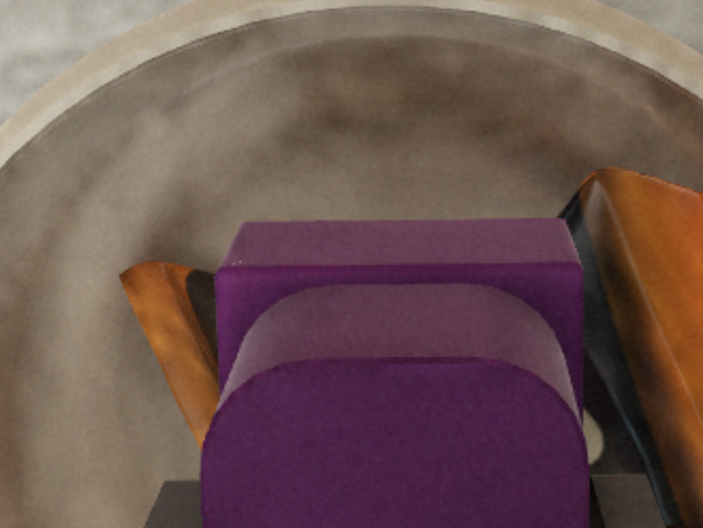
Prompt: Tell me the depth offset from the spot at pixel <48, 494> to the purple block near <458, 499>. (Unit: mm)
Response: around -90 mm

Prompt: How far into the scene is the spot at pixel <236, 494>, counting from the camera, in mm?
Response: around 118 mm

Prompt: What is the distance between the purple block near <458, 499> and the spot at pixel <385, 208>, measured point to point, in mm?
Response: around 100 mm

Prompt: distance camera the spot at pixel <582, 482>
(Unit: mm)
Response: around 117 mm

